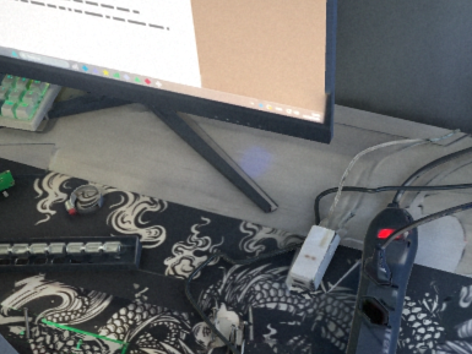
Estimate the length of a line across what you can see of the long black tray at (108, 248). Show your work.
Actual size ~ 3.7 cm
Edge pixels: (62, 237), (62, 271)
Size in the image = 271 - 237 = 34 px
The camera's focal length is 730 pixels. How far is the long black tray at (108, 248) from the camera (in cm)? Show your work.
Depth = focal length * actual size / size in the image = 730 * 3.7 / 34 = 79.4 cm
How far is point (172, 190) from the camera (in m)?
0.822
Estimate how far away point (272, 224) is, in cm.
79.3
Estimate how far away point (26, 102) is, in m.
0.857
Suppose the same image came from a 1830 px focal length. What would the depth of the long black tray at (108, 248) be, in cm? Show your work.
Depth = focal length * actual size / size in the image = 1830 * 3.7 / 34 = 199.1 cm
